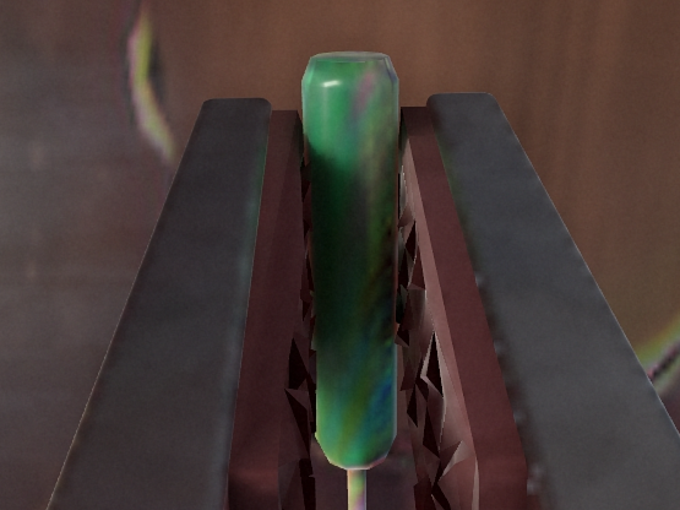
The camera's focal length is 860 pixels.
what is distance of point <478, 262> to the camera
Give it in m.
~0.046m.
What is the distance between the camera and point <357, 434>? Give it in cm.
~6.9cm.
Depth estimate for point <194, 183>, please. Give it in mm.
~55mm.
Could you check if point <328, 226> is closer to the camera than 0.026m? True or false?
False.
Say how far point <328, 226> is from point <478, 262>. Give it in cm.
~1.9cm.
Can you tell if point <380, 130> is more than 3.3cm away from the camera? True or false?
True.
